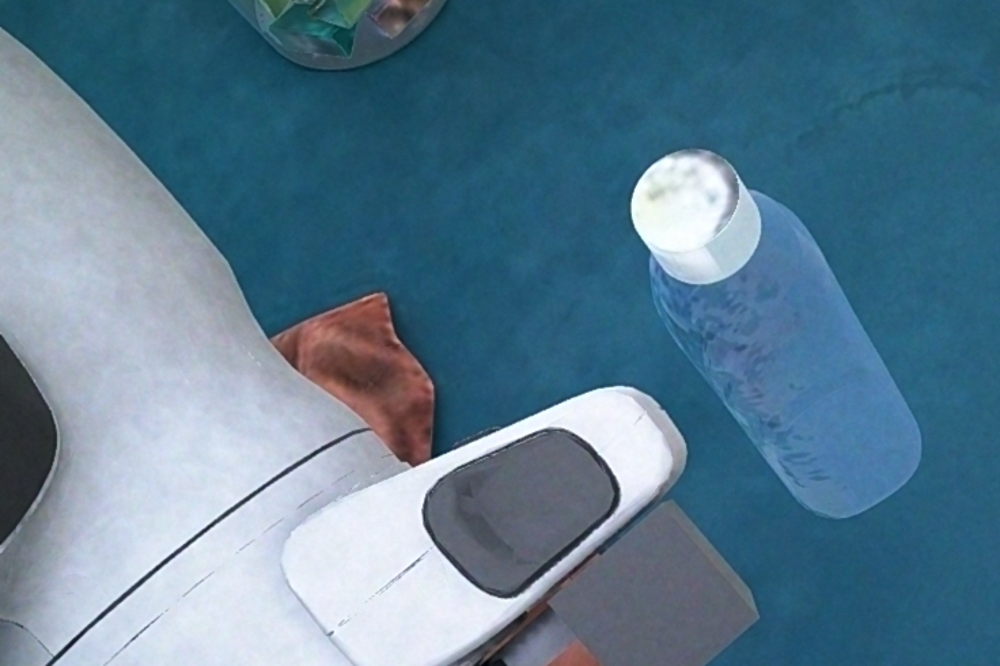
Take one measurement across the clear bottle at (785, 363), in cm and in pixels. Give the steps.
Actual span: about 4.7 cm
Opposite edges: (724, 404), (857, 316)
Apparent span = sqrt((857 - 724)^2 + (404 - 316)^2) = 159 px
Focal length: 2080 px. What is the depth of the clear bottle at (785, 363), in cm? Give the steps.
Distance from the camera = focal length * actual span / apparent span = 2080 * 4.7 / 159 = 61.5 cm
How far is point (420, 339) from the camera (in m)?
0.786
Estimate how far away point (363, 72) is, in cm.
84.2
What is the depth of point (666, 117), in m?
0.789
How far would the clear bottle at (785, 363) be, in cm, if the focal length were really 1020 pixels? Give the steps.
Distance from the camera = focal length * actual span / apparent span = 1020 * 4.7 / 159 = 30.2 cm
